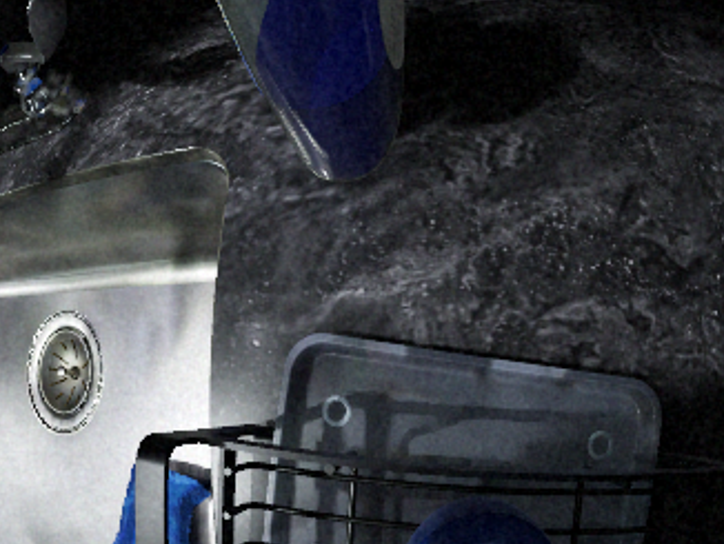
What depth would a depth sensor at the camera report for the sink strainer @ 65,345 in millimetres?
407 millimetres

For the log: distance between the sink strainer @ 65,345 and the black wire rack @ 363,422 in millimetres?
389 millimetres

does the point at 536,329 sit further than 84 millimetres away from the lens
Yes

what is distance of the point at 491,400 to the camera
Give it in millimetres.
174 millimetres

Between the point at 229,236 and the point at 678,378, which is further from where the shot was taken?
The point at 229,236

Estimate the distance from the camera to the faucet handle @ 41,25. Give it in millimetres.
167 millimetres

